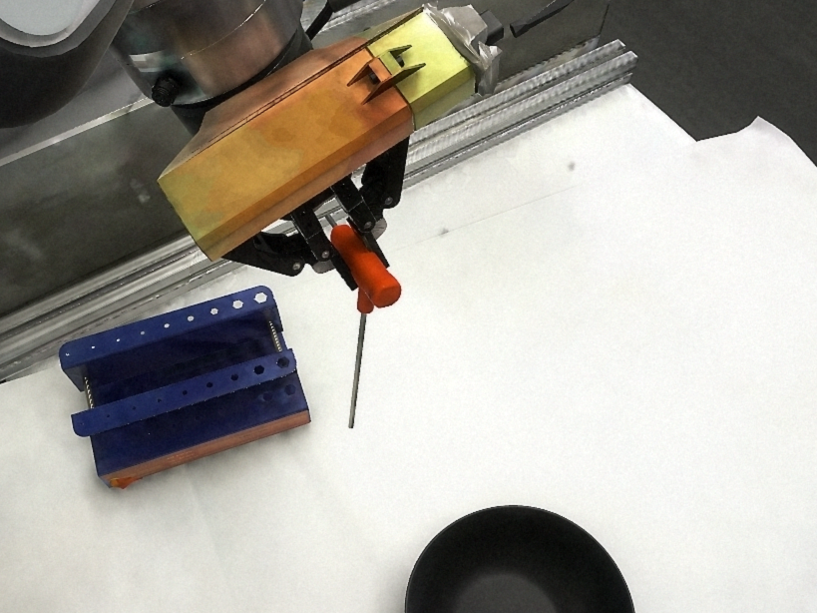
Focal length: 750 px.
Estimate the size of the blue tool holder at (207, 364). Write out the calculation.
True size: about 19.0 cm
Edge pixels: (71, 423), (292, 349)
Size in the image = sqrt((292 - 71)^2 + (423 - 349)^2) = 233 px
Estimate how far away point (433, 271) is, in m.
0.785
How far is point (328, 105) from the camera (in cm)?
30.7
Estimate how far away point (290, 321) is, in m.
0.756
